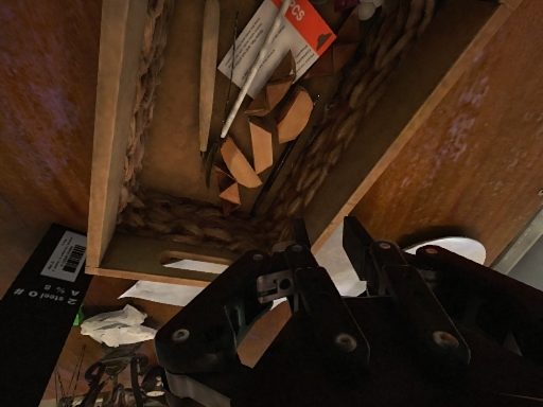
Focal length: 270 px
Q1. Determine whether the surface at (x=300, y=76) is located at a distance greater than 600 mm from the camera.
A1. No.

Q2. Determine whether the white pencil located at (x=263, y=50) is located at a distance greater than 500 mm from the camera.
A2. No.

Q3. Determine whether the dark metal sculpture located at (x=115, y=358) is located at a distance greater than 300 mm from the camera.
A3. Yes.

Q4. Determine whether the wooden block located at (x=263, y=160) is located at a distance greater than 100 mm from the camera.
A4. Yes.

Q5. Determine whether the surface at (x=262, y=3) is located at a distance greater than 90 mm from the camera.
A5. Yes.

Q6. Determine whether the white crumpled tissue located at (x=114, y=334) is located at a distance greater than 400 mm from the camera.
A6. Yes.

